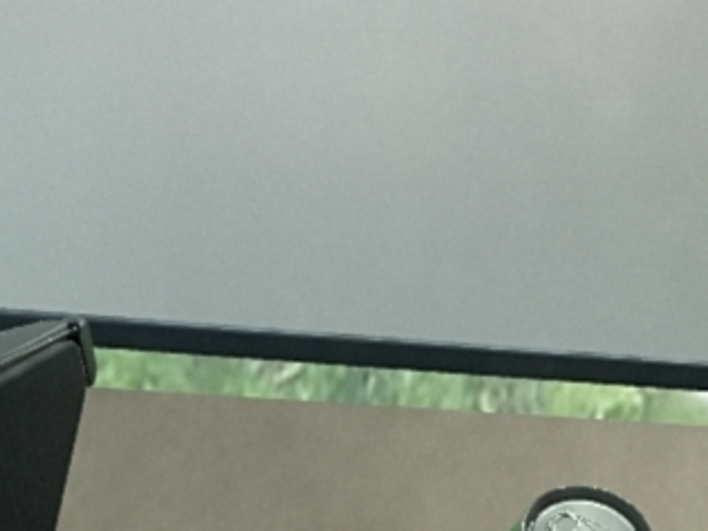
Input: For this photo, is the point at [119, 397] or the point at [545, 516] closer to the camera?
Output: the point at [545, 516]
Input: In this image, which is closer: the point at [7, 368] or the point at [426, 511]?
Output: the point at [7, 368]
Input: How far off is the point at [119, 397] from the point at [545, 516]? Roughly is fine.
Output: 29 cm
